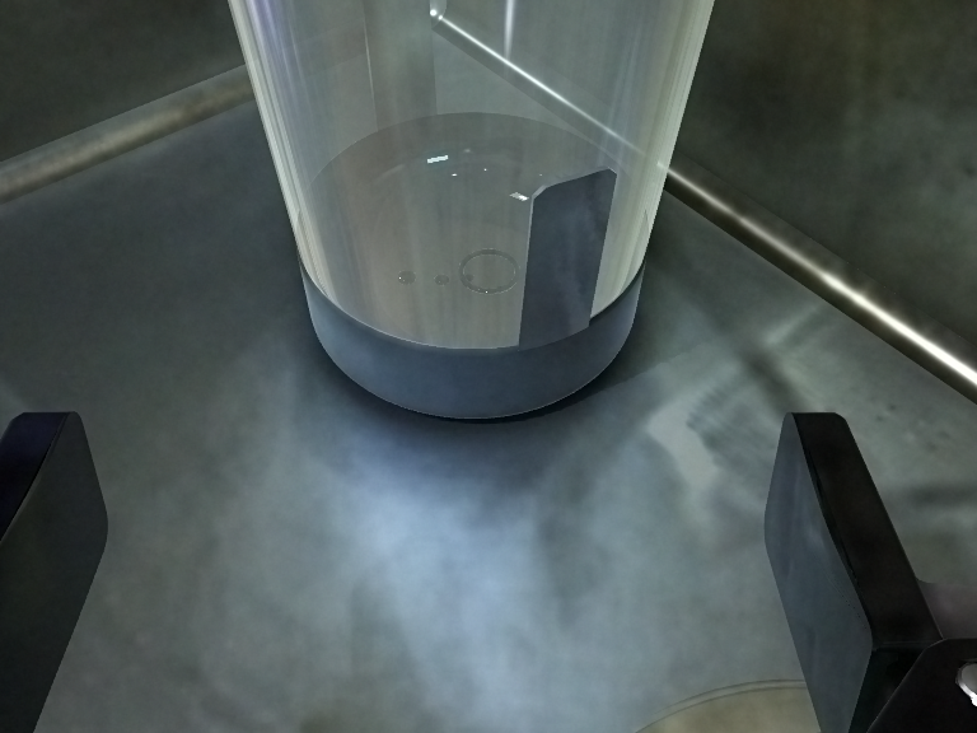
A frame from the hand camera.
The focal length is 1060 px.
Q: How far forward is the spot at pixel (973, 166), measured from the fingertips along where the gripper points in centimeters?
A: 6.9 centimeters
Q: How far in front of the tool tip does the spot at pixel (716, 131) sit along the gripper's axis, ignoring sideways offset in centimeters?
A: 12.0 centimeters
Q: Depth reading at the spot at pixel (171, 381) in centimeters?
A: 22.9 centimeters
Q: Give me the side offset to the spot at pixel (171, 381), measured from the fingertips. Report lengths in centimeters.
A: 6.1 centimeters to the left
Q: The gripper must shift which way to line up with the spot at pixel (716, 131), left or right?
A: Right
Q: The spot at pixel (973, 166) is to the right of the end effector, true? Yes or no?
A: Yes
